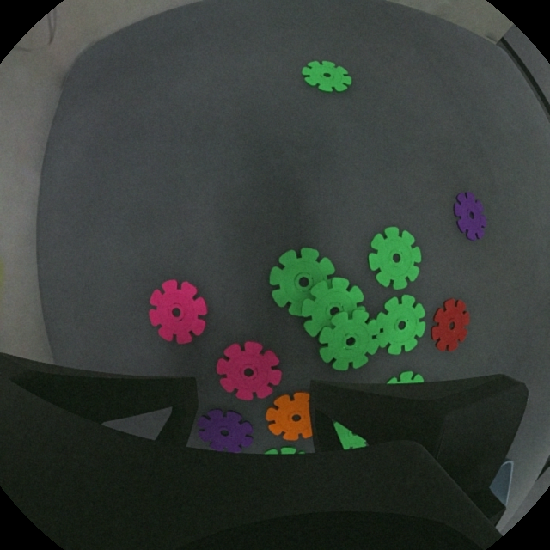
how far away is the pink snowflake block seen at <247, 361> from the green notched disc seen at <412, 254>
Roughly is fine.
About 10 cm
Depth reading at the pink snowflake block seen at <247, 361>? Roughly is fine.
About 11 cm
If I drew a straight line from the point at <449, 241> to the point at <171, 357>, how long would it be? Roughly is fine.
About 17 cm
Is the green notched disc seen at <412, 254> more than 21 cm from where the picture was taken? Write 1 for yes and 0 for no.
0
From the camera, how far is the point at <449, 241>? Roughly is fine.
About 11 cm
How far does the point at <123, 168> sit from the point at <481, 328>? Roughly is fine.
About 25 cm
